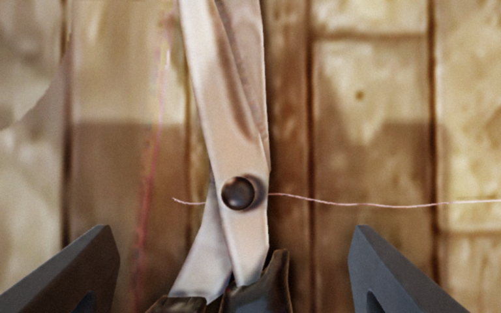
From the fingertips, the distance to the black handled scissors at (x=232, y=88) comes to 4.0 cm.
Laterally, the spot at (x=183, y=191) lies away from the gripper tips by 1.5 cm left.
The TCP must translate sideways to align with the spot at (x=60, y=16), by 5.1 cm left.
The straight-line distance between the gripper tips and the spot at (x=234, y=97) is 3.7 cm.
